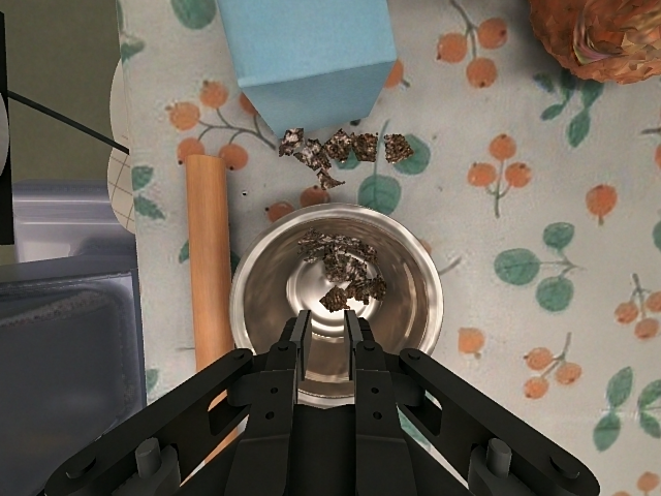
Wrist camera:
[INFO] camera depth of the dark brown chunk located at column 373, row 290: 7 inches
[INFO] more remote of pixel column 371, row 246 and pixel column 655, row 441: pixel column 655, row 441
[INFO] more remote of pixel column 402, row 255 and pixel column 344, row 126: pixel column 344, row 126
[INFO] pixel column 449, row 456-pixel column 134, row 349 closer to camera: pixel column 449, row 456
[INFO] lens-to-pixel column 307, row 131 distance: 7 inches
